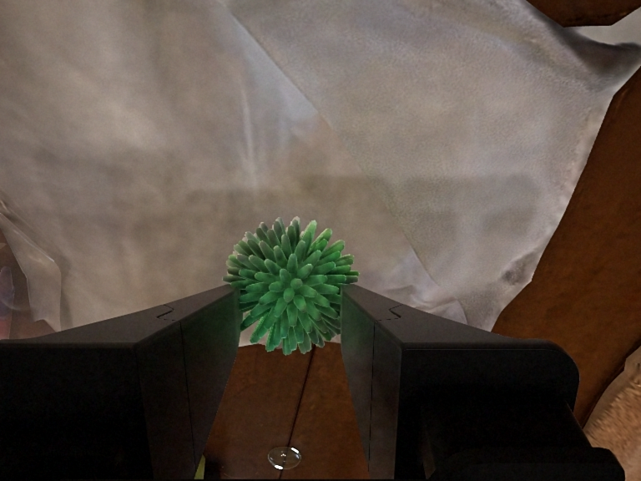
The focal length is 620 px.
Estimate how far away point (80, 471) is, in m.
0.099
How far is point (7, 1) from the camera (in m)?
0.157
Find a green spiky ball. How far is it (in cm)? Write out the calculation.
Location: (300, 311)
Endpoints: (272, 224), (314, 344)
Span in the image = √((314 − 272)² + (344 − 224)²) = 127 px
Physical span ≈ 3.4 cm
Distance = focal length × physical span ÷ span in the image = 620 × 3.4 ÷ 127 = 16.6 cm
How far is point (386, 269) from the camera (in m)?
0.227
